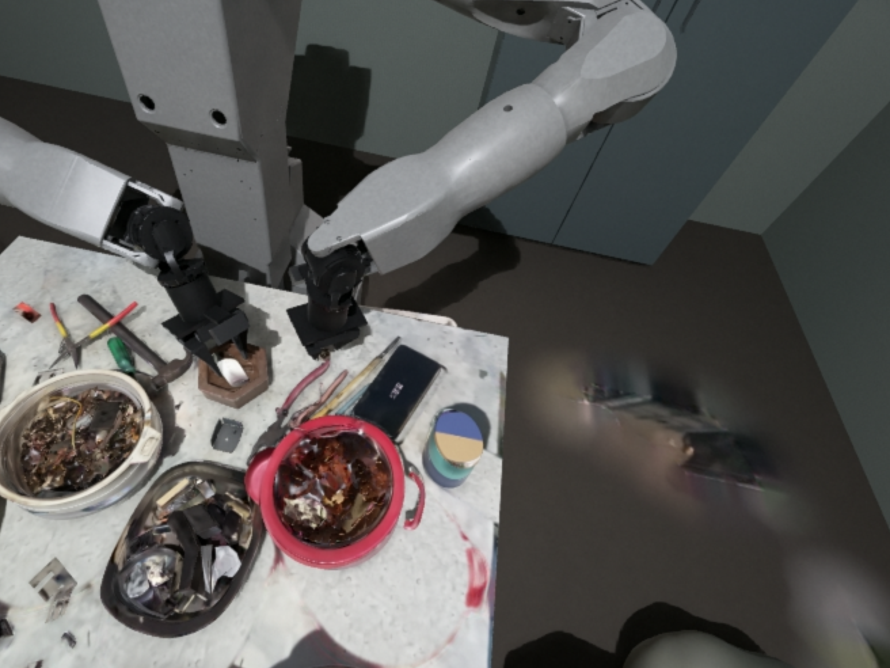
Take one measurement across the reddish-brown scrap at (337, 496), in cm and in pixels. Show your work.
True size ≈ 13.8 cm
Opposite edges: (293, 451), (368, 527)
Apparent size = √((368 − 293)² + (527 − 451)²) = 107 px
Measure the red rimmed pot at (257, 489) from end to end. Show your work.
True size ≈ 18.4 cm
Opposite edges: (265, 527), (400, 458)
Apparent size = √((400 − 265)² + (527 − 458)²) = 152 px
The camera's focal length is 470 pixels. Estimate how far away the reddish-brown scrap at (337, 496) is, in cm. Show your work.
Distance from the camera = focal length × true size / apparent size = 470 × 13.8 / 107 = 60.6 cm
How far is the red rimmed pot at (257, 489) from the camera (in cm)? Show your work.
Distance from the camera = focal length × true size / apparent size = 470 × 18.4 / 152 = 56.9 cm
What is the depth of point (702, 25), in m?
1.381
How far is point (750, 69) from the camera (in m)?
1.442
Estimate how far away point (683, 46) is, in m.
1.432
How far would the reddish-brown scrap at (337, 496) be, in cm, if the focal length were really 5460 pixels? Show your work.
Distance from the camera = focal length × true size / apparent size = 5460 × 13.8 / 107 = 704.2 cm
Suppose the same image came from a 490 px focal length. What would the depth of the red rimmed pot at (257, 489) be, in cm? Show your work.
Distance from the camera = focal length × true size / apparent size = 490 × 18.4 / 152 = 59.3 cm
